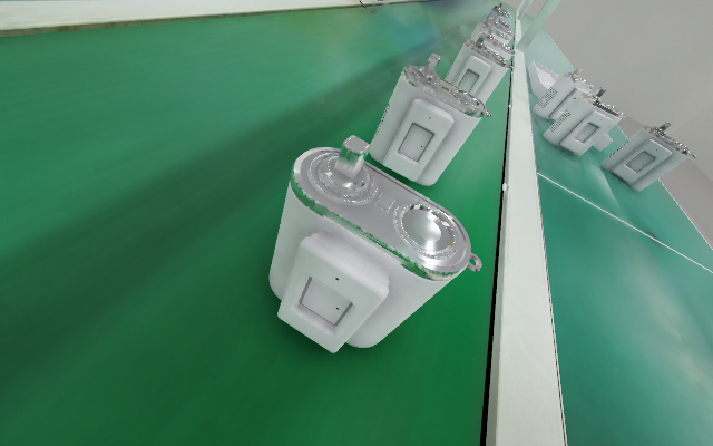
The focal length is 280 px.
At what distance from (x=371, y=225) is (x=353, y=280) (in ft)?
0.063

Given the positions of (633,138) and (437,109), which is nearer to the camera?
(437,109)

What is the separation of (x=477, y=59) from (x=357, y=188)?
39.7 centimetres

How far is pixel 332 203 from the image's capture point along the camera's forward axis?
0.312ft

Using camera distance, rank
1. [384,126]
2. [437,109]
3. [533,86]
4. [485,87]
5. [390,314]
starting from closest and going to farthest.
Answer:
[390,314] → [437,109] → [384,126] → [485,87] → [533,86]

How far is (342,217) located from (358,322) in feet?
0.138

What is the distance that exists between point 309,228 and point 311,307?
4.2 cm

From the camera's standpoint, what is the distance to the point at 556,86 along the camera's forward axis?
0.535 m

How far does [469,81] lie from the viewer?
410 millimetres

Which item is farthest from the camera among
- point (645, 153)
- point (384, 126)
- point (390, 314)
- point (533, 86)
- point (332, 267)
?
point (533, 86)

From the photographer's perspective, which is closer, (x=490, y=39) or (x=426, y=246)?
(x=426, y=246)

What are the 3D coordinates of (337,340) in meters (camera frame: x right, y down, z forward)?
(-0.009, 0.052, 0.123)

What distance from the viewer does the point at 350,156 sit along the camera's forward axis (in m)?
0.094

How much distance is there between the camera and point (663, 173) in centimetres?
43.9

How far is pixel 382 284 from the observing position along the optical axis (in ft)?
0.301

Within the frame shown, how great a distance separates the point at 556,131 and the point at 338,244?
528 millimetres

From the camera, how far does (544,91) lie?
66.6cm

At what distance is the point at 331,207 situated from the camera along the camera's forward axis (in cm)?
9.3

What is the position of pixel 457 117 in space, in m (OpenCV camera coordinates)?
(0.078, -0.081, 0.215)

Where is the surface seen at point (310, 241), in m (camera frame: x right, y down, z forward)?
(-0.015, 0.006, 0.093)

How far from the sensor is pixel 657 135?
1.401 feet

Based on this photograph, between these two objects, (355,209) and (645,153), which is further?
(645,153)
